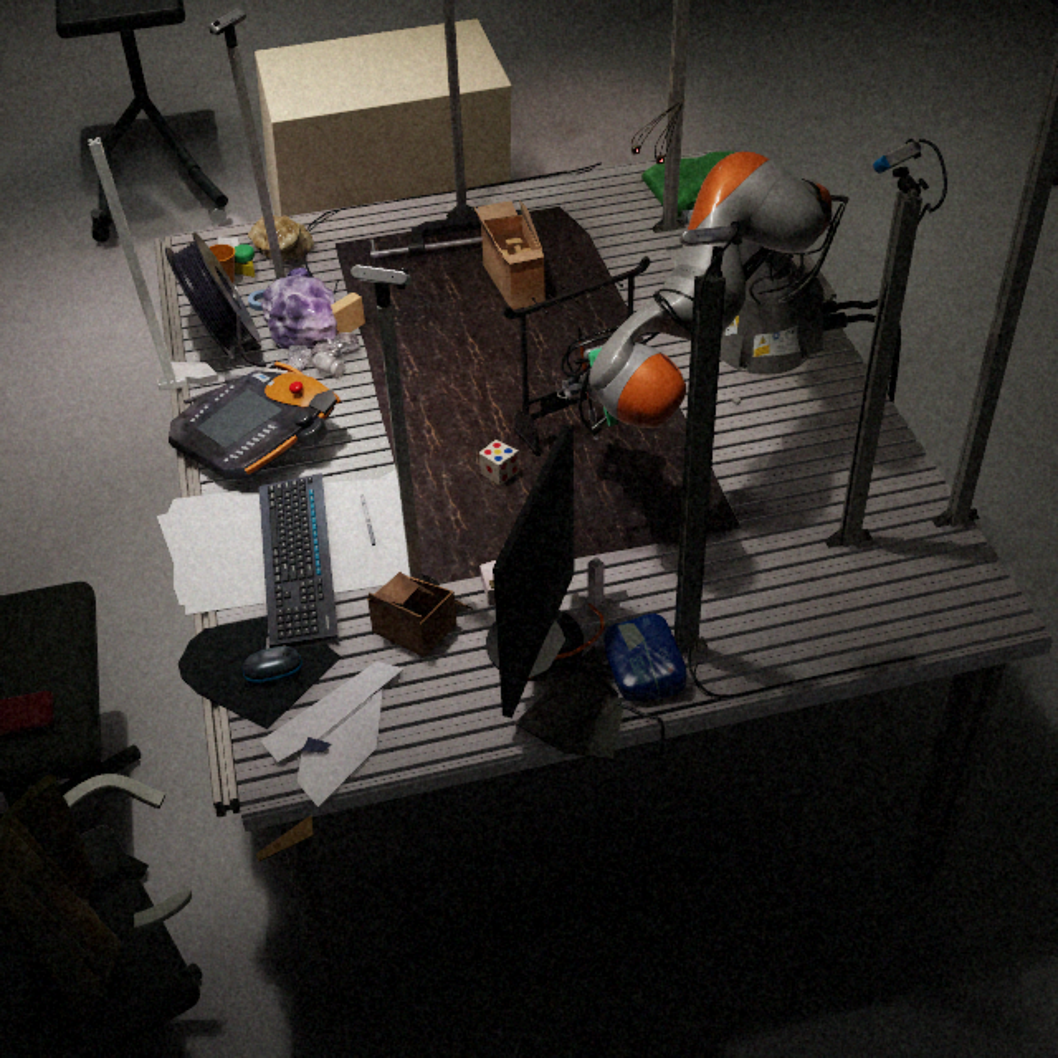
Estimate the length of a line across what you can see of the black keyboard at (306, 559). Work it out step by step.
Physical size ≈ 12.6 cm
Edge pixels: (263, 563), (330, 557)
Size in the image = √((330 - 263)² + (563 - 557)²) = 67 px
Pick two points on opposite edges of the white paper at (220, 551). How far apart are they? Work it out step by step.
Physical size ≈ 16.8 cm
Edge pixels: (171, 558), (262, 546)
Size in the image = √((262 - 171)² + (558 - 546)²) = 92 px
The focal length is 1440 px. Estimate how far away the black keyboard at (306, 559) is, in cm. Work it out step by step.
Distance = focal length · physical size / size in the image = 1440 · 12.6 / 67 = 270.8 cm
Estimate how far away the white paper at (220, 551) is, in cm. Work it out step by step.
Distance = focal length · physical size / size in the image = 1440 · 16.8 / 92 = 263.0 cm
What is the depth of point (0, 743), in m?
2.766
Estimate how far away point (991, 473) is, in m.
3.919
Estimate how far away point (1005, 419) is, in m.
4.082
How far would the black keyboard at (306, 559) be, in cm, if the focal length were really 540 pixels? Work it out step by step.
Distance = focal length · physical size / size in the image = 540 · 12.6 / 67 = 101.6 cm
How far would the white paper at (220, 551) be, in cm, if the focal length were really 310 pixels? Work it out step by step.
Distance = focal length · physical size / size in the image = 310 · 16.8 / 92 = 56.6 cm
